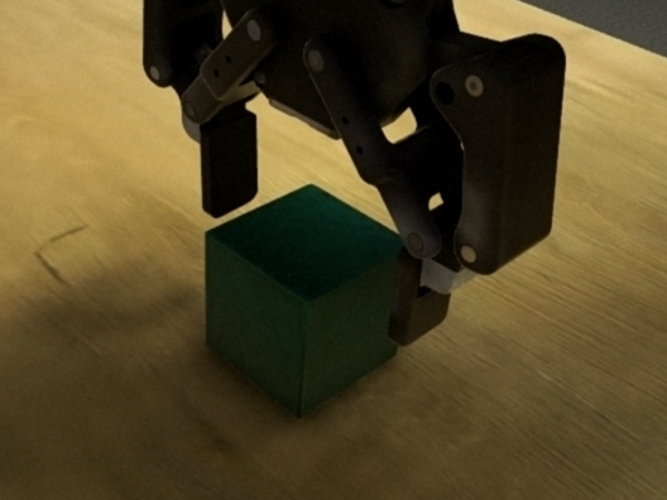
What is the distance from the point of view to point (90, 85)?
1.691 ft

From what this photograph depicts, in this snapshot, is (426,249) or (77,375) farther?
(77,375)

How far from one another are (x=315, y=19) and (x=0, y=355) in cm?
16.7

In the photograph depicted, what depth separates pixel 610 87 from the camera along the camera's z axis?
549mm

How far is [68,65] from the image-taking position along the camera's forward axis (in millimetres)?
534

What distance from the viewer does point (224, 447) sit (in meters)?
0.31

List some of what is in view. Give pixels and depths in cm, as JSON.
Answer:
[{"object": "green block", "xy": [269, 279], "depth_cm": 30.6}]

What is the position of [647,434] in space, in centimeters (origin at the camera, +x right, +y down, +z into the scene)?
(10.5, 6.2, 33.2)

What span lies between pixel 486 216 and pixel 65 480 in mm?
153

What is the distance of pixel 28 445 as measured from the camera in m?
0.31

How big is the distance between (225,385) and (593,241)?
17.9 centimetres

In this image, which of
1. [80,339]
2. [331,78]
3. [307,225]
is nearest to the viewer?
[331,78]

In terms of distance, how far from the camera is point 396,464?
1.029 feet

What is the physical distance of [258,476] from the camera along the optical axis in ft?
1.00

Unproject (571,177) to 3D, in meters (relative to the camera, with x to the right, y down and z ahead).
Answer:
(0.112, -0.034, 0.467)

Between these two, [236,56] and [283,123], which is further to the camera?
[283,123]

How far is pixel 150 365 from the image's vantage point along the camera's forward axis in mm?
343

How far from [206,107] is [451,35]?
100 mm
